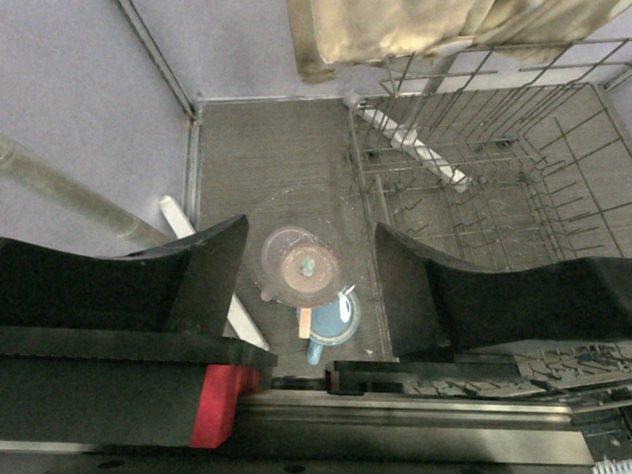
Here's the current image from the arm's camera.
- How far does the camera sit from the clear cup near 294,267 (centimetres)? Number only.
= 22.3
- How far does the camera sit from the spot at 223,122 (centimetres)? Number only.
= 55.7
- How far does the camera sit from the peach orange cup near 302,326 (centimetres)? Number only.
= 29.7
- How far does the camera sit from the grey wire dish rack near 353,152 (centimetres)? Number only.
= 38.4
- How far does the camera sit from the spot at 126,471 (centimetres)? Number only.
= 2.3
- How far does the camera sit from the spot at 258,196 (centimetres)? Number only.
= 50.5
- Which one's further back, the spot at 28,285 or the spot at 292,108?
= spot at 292,108
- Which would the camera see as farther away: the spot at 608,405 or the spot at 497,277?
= spot at 608,405
